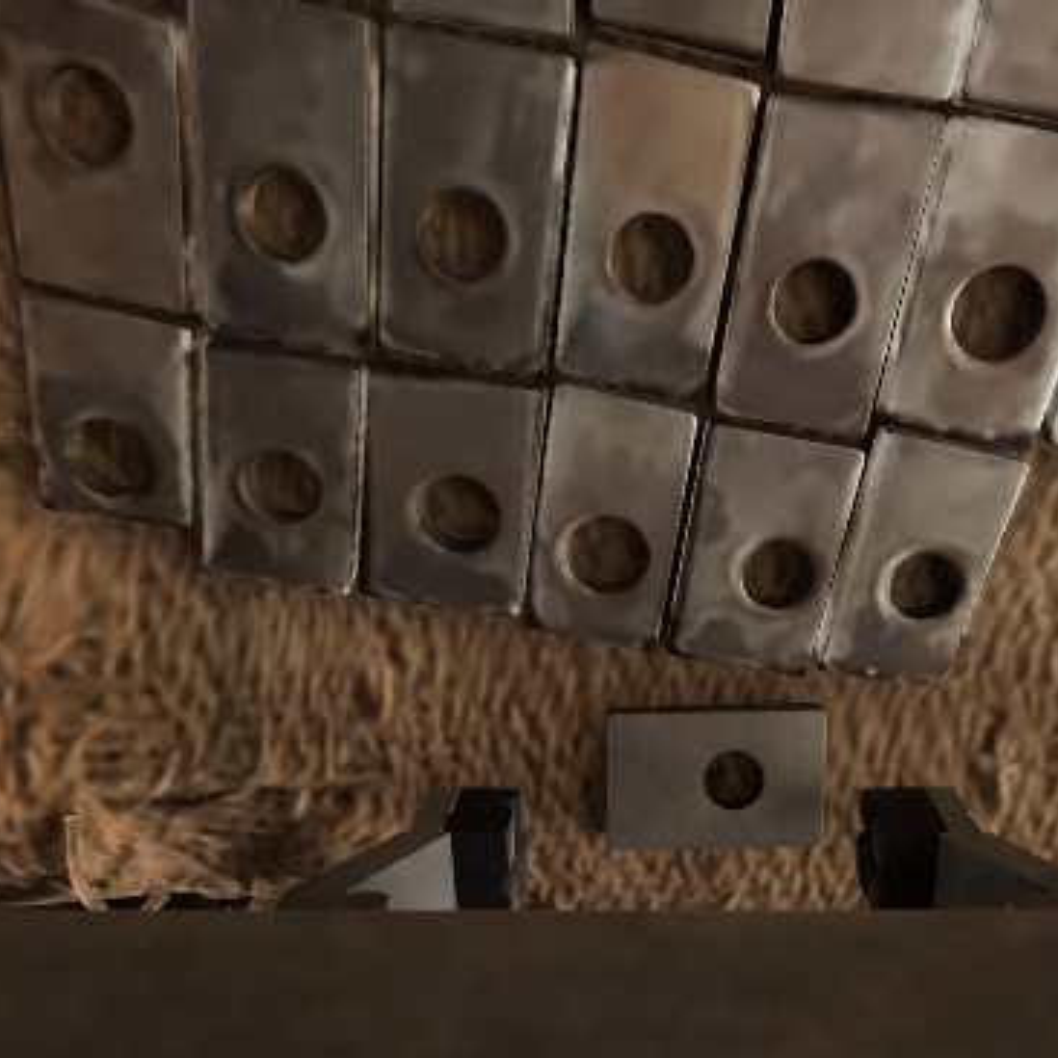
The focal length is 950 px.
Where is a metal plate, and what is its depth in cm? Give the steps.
Position in the image: (674, 747)
Opposite edges: (604, 776), (823, 776)
Apparent size = 823 − 604 = 219 px
Real size ≈ 3.8 cm
Depth = focal length × real size / apparent size = 950 × 3.8 / 219 = 16.5 cm
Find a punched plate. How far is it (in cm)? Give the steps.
Position in the image: (672, 122)
Opposite edges: (569, 208), (730, 238)
Apparent size = √((730 − 569)² + (238 − 208)²) = 164 px
Real size ≈ 2.2 cm
Depth = focal length × real size / apparent size = 950 × 2.2 / 164 = 12.7 cm
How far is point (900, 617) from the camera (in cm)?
15.6
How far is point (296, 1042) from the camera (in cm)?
8.6
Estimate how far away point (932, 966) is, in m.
0.095
